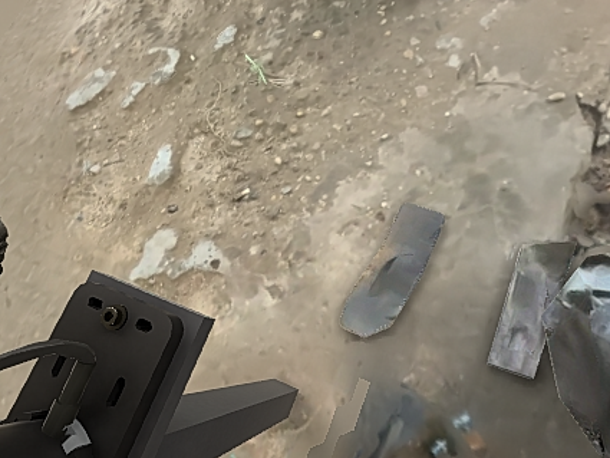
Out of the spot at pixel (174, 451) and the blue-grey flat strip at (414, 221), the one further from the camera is the blue-grey flat strip at (414, 221).
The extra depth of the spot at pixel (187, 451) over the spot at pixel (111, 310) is 2 inches.
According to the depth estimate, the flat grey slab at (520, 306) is 17 inches from the camera.
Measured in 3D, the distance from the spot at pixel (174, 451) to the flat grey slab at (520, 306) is 18 inches.
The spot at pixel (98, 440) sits 6 inches from the camera.
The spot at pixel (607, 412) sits 11 inches from the camera.
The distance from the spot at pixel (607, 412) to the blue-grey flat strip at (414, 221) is 13 inches.
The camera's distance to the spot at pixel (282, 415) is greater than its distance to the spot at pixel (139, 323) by 10 inches.
